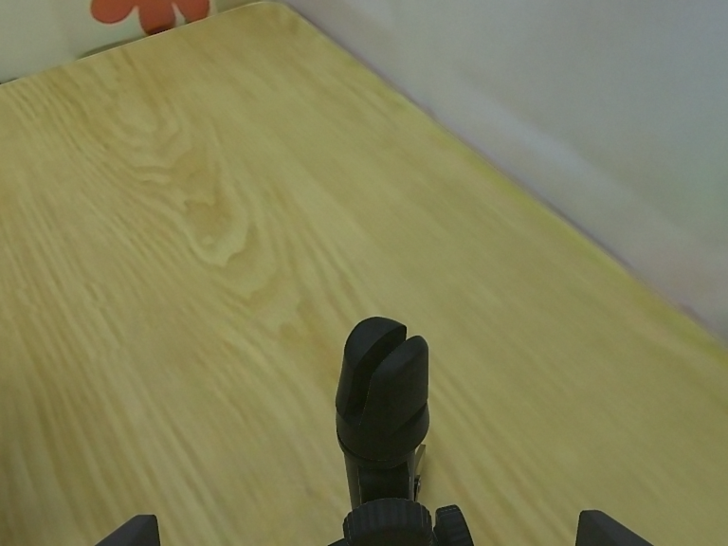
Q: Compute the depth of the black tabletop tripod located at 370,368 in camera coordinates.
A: 176 mm
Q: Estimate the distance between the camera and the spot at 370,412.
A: 174 mm
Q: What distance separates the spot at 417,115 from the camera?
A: 578 mm
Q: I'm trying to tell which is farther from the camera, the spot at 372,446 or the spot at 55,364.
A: the spot at 55,364
